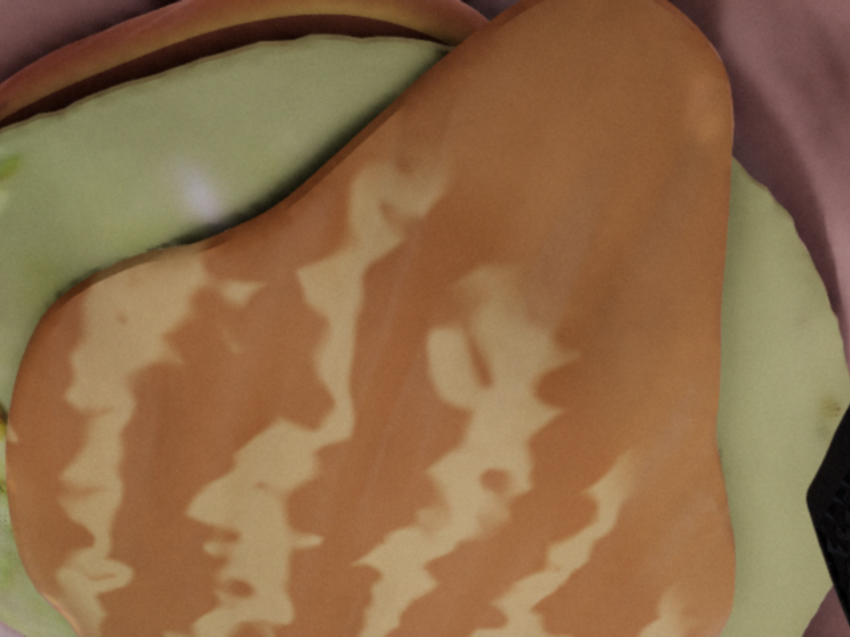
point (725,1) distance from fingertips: 6.6 centimeters
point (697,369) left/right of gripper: right
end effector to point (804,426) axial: 2.5 centimeters
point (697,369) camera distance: 10.8 centimeters
